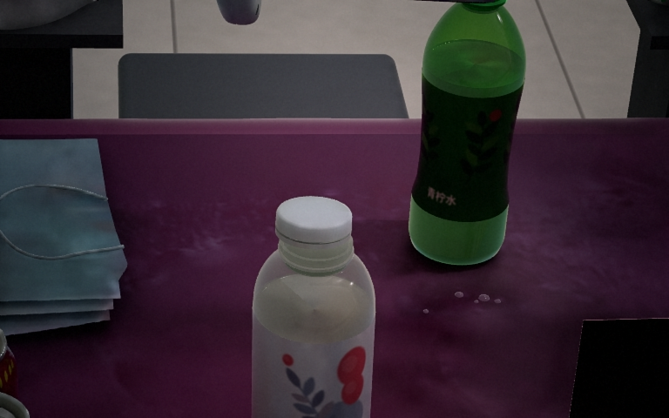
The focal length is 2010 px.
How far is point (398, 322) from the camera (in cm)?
125.5
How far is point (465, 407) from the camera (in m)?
1.187
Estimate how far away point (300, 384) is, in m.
1.052
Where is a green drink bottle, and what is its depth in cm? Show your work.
Position in the image: (454, 64)
Edges: (420, 127), (513, 135)
Size in the image = √((513 - 420)² + (135 - 127)²) = 93 px
Physical size ≈ 5.9 cm
Depth = focal length · physical size / size in the image = 2010 · 5.9 / 93 = 127.5 cm
